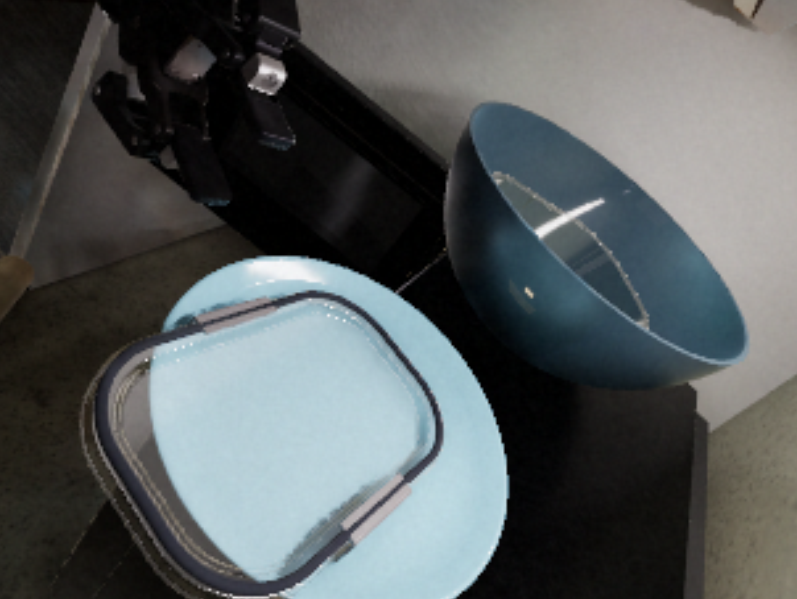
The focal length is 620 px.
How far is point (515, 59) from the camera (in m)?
0.713
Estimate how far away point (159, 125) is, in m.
0.306
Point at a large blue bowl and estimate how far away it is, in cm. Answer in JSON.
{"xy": [603, 349], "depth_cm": 41.6}
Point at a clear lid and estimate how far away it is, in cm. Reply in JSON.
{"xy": [323, 452], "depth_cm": 32.0}
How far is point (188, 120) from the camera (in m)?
0.329
